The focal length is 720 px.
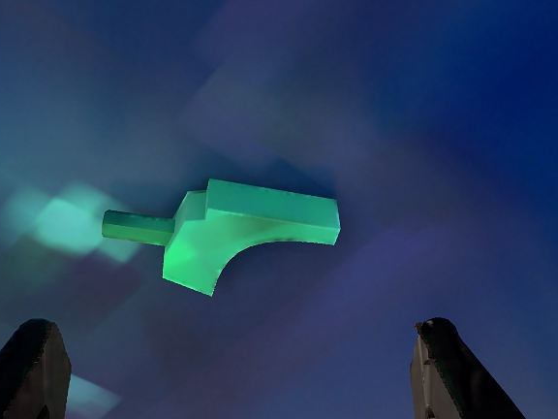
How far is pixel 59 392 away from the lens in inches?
4.66

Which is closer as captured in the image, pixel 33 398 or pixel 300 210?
pixel 33 398

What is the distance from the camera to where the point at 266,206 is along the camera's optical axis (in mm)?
135

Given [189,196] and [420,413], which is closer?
[420,413]

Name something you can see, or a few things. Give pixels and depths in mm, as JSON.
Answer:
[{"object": "teal trigger", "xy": [236, 225], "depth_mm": 133}]

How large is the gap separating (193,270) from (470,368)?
0.059 meters

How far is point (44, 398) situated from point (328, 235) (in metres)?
0.057

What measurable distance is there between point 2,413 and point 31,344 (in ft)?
0.053

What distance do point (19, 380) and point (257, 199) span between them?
0.178ft

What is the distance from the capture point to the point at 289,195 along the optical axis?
0.139 metres

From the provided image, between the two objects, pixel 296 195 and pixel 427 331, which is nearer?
pixel 427 331

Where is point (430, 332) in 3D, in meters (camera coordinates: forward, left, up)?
(0.113, -0.024, -0.019)

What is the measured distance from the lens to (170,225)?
0.455 feet

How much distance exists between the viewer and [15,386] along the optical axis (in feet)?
0.326

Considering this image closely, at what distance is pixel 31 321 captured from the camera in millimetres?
116

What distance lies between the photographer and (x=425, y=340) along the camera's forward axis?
112 millimetres

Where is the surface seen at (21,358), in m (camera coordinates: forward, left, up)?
(0.105, 0.038, -0.022)

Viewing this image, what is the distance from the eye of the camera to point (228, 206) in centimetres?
13.2
